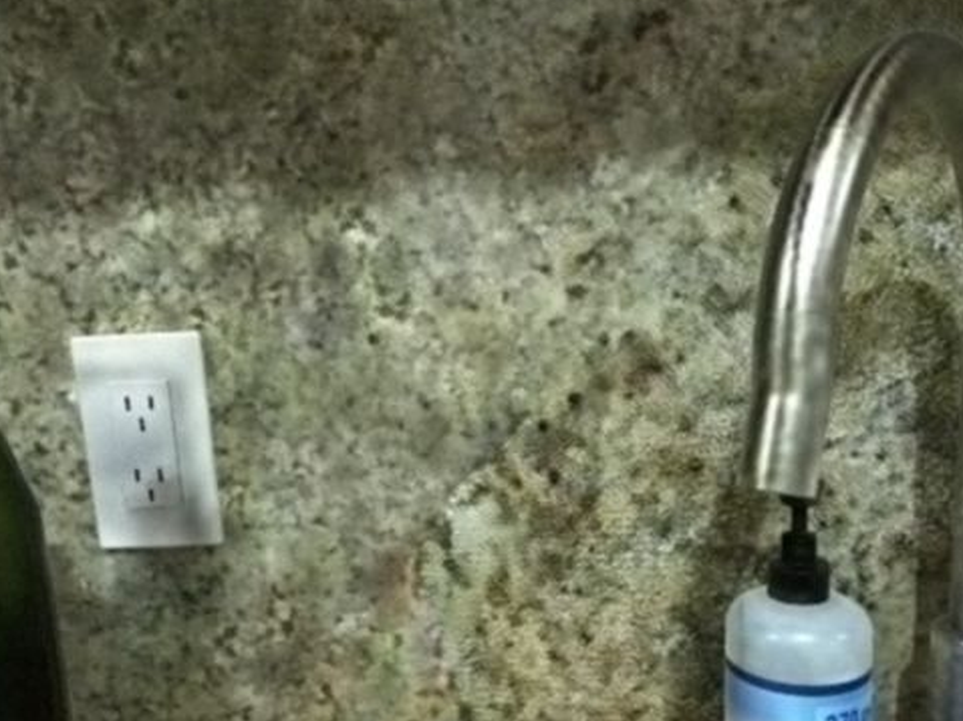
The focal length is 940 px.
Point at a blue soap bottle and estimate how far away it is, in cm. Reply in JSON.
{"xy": [796, 617], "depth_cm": 41.0}
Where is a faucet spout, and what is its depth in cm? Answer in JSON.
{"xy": [780, 379], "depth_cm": 26.3}
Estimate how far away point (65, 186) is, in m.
0.469
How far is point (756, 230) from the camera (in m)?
0.452
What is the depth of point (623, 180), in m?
0.451
